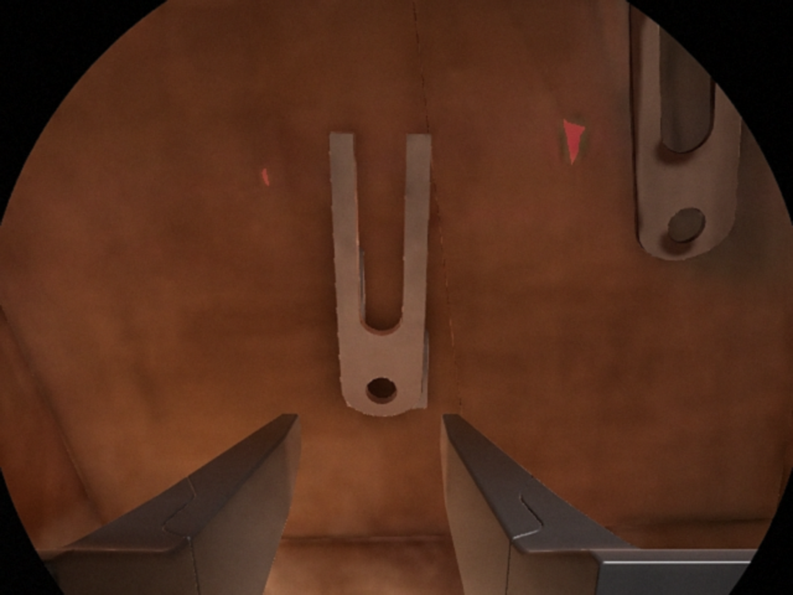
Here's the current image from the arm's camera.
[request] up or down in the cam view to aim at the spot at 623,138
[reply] up
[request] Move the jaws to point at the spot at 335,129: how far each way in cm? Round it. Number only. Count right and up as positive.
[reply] -1, +7
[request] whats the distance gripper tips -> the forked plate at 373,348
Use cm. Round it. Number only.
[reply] 3
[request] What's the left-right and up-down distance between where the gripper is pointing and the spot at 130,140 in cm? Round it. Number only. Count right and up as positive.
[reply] -6, +7
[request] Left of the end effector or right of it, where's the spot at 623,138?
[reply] right
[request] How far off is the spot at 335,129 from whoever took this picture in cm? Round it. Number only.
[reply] 12
